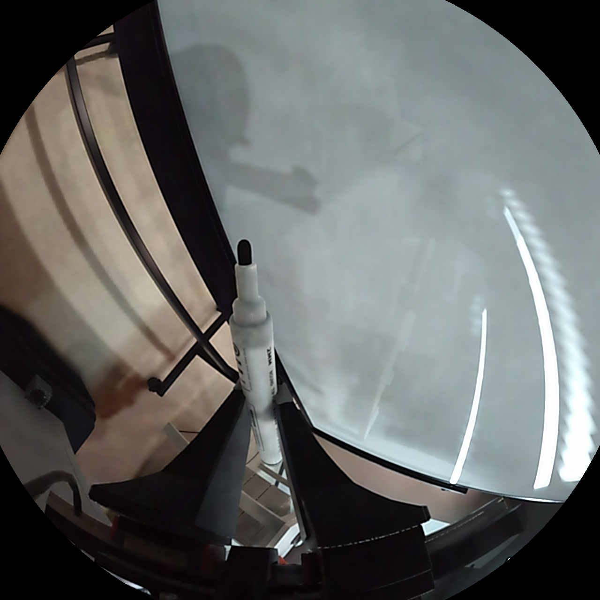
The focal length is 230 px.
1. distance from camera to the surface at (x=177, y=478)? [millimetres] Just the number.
44
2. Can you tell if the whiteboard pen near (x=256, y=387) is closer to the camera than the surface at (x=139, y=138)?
Yes
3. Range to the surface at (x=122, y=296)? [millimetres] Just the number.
628
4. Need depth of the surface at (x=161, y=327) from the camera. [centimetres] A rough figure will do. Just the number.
80
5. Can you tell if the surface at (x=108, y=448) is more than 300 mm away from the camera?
Yes
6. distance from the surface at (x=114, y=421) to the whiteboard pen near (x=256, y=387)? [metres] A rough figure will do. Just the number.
1.04
